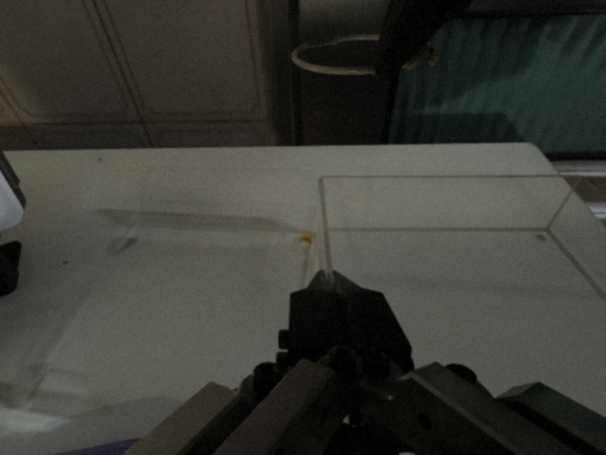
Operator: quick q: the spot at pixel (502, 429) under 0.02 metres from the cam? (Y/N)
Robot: N
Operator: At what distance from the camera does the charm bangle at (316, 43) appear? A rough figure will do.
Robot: about 0.18 metres
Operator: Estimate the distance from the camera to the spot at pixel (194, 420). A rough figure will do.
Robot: about 0.04 metres
